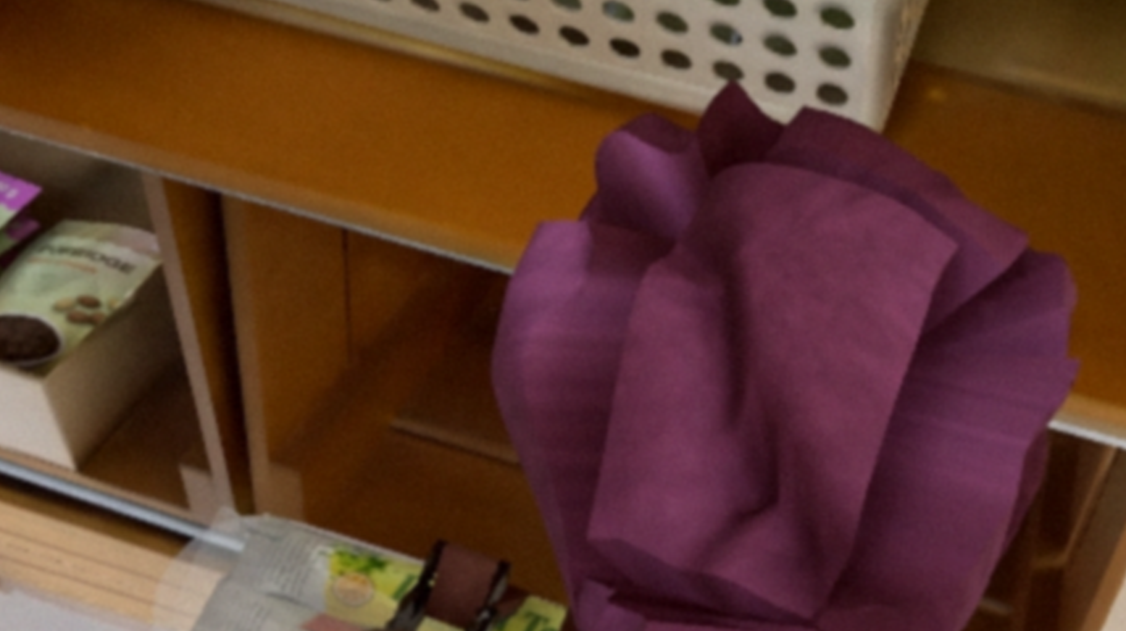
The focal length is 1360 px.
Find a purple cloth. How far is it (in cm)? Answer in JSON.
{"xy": [811, 348], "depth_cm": 17.2}
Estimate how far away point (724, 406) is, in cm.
18.0
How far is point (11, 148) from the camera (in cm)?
107.3
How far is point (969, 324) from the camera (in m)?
0.211
